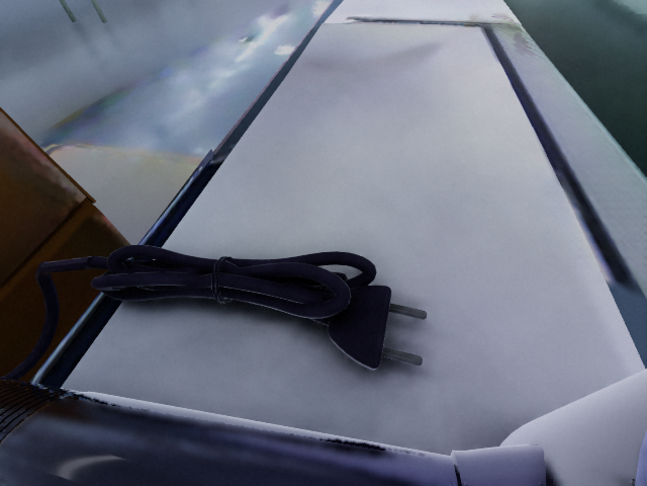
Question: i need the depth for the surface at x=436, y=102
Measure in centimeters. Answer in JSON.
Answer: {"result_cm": 26.1}

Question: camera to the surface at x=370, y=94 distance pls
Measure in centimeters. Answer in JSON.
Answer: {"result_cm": 27.6}

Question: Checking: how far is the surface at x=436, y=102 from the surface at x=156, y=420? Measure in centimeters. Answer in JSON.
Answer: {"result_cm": 30.7}

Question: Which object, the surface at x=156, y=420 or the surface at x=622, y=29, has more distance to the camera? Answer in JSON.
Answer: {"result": "surface at x=622, y=29"}

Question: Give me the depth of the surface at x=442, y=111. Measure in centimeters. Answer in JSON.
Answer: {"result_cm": 25.0}

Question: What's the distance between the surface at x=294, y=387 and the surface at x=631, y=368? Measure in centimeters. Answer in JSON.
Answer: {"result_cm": 14.3}

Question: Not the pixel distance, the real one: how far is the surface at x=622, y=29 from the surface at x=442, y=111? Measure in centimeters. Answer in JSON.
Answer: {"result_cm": 41.9}

